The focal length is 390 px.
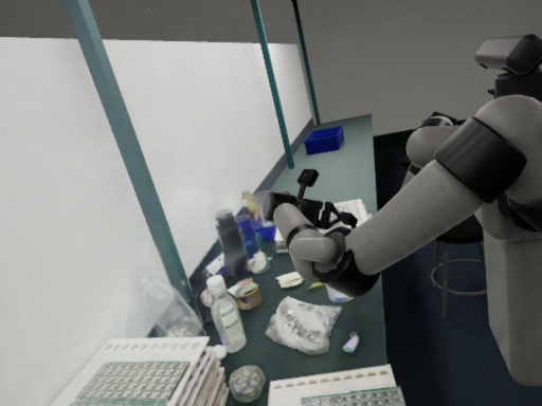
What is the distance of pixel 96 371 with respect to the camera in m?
0.865

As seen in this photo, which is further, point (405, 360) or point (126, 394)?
point (405, 360)

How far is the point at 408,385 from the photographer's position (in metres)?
1.741

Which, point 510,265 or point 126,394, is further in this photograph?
point 126,394

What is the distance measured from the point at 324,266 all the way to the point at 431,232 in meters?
0.152

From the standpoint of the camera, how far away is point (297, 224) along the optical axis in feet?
2.247

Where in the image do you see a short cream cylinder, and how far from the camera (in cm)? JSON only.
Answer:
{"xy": [257, 263], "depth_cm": 146.3}

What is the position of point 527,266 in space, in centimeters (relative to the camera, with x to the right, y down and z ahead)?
(37.5, 9.3, 56.7)

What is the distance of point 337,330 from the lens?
3.517 feet

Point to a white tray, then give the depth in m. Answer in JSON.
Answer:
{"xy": [317, 377], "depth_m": 0.913}

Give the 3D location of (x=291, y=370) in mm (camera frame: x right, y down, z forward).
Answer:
(52, 420, 971)

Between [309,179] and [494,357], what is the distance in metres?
1.454

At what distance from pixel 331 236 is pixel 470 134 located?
227 mm

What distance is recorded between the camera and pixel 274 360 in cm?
102.1

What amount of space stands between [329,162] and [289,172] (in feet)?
0.979

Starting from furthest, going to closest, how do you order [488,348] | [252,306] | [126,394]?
[488,348] > [252,306] > [126,394]

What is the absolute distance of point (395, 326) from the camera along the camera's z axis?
211.9 centimetres

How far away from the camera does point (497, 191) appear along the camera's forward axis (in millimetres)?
431

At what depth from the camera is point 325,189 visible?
222.7cm
